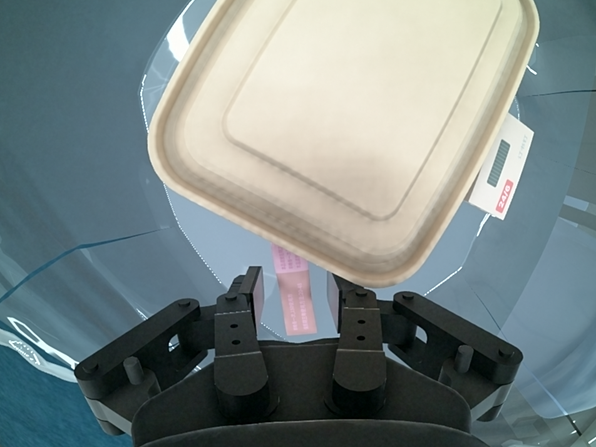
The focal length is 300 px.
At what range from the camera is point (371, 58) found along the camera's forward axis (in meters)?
0.088

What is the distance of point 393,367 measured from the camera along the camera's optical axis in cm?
7.1

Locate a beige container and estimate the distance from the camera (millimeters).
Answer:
(331, 91), 92 millimeters

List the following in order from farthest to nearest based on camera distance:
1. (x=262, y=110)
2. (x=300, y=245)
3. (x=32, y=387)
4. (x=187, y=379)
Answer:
1. (x=32, y=387)
2. (x=300, y=245)
3. (x=262, y=110)
4. (x=187, y=379)

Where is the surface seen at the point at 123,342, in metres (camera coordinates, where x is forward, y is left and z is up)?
(0.079, 0.057, -0.038)

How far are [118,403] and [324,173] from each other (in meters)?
0.097

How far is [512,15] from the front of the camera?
0.273 ft

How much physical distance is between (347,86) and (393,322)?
8.9 centimetres

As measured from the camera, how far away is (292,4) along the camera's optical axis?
8.3cm

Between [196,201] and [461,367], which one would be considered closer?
[461,367]

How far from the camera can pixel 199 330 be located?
106mm

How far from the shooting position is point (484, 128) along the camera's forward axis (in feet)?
0.355

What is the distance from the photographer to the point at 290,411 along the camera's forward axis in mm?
58

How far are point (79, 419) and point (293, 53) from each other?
37.4 centimetres

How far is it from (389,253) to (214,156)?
0.247ft

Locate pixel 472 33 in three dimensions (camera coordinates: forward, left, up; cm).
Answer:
(8.5, -6.8, 7.4)

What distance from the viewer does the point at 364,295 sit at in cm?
11.3

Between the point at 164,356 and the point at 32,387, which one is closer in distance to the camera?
the point at 164,356

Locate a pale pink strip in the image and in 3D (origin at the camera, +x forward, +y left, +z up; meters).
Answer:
[295, 324], at (0.166, 0.002, -0.059)
